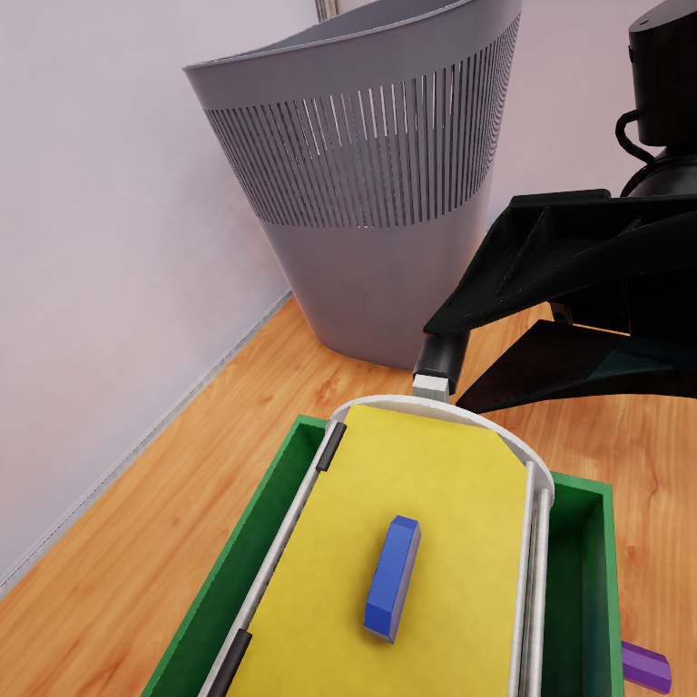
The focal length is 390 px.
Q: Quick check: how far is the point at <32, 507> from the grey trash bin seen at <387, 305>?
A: Measured point to point, the point at <32, 507> and the grey trash bin seen at <387, 305> are 39.0 cm apart.
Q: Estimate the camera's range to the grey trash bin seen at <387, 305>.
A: The estimated depth of the grey trash bin seen at <387, 305> from the camera is 37.5 cm.
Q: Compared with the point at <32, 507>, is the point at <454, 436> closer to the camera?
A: yep
